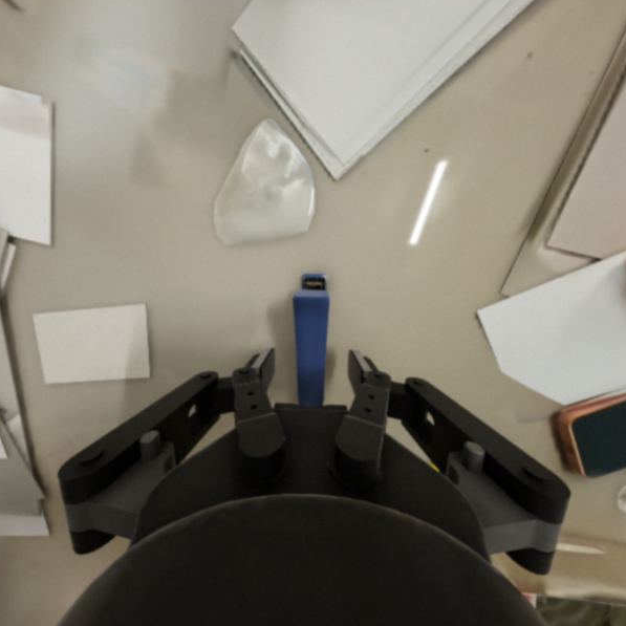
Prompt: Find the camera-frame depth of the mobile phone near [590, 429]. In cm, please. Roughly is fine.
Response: ~19 centimeters

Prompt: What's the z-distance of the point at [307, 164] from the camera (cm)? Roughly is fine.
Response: ~15 centimeters

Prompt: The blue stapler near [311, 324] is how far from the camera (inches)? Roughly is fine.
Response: ~5 inches

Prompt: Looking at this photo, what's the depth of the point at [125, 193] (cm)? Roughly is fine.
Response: ~15 centimeters

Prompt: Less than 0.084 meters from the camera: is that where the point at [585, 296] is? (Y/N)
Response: N

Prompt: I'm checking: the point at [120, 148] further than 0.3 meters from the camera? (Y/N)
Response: N

